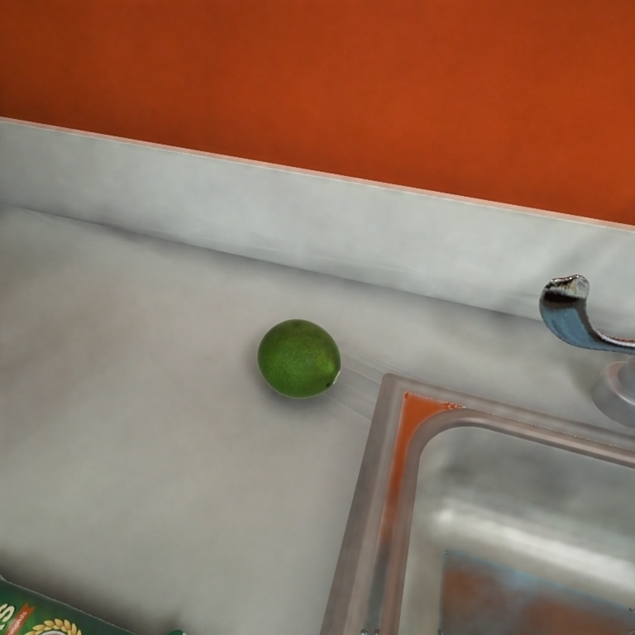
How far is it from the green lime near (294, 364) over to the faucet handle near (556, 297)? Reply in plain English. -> It comes to 17.9 centimetres.
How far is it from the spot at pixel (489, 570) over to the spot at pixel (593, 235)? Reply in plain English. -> It comes to 28.8 centimetres.
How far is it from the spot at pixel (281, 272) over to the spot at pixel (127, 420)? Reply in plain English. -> It comes to 22.0 centimetres.
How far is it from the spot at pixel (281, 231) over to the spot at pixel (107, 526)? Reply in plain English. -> It comes to 30.0 centimetres.
